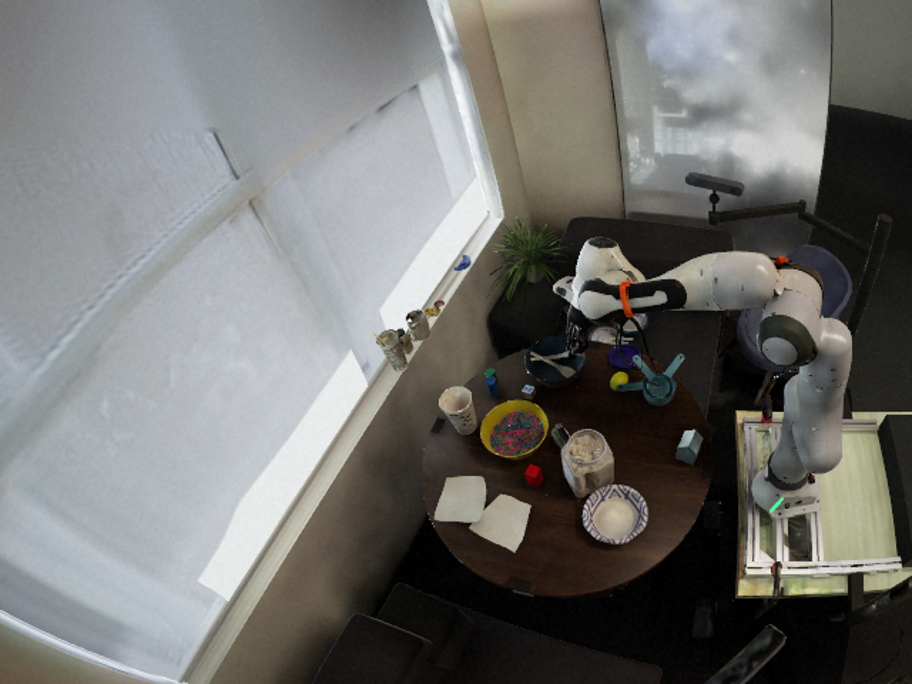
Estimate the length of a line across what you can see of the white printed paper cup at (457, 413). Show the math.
Real size ≈ 13.2 cm
Edges: (452, 387), (462, 434)
Apparent size = sqrt((462 - 452)^2 + (434 - 387)^2) = 48 px
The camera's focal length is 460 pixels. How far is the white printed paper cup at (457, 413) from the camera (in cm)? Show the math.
Depth = focal length * real size / apparent size = 460 * 13.2 / 48 = 126.5 cm
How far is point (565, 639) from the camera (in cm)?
165.2
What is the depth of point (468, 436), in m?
1.256
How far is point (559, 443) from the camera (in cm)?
112.8
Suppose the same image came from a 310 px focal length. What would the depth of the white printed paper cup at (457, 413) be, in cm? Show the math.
Depth = focal length * real size / apparent size = 310 * 13.2 / 48 = 85.2 cm
